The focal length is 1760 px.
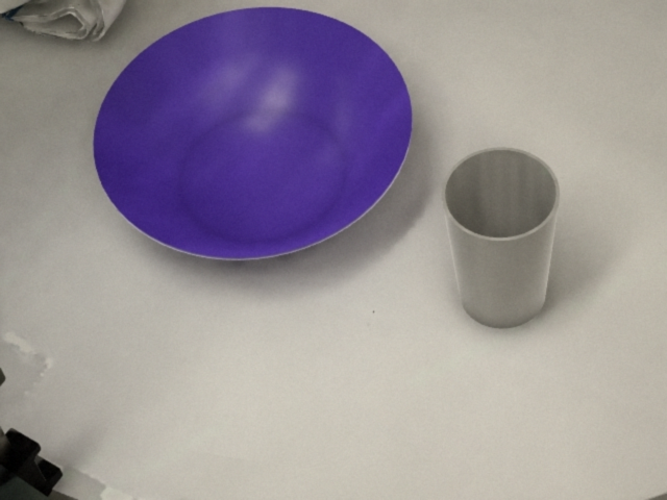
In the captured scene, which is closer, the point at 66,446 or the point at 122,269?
the point at 66,446

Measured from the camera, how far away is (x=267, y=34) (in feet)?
3.788

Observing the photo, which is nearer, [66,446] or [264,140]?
[66,446]

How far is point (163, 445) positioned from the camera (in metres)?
1.029

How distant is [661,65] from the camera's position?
116.0cm

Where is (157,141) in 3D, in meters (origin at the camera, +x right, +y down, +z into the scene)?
(-0.114, -0.071, 1.137)

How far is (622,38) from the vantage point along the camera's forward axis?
117.7 cm

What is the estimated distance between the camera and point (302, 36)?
1150 mm

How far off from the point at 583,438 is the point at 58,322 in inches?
12.95

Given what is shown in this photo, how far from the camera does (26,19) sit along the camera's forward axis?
1.224 metres

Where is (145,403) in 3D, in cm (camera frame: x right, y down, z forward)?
(-11.2, 9.2, 104.6)

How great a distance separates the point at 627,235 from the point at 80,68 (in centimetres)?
39.4

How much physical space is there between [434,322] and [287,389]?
0.321 ft

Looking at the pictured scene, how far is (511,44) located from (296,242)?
0.739ft

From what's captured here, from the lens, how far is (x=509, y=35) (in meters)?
1.187

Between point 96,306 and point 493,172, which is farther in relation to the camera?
point 96,306

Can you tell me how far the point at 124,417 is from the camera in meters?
1.042
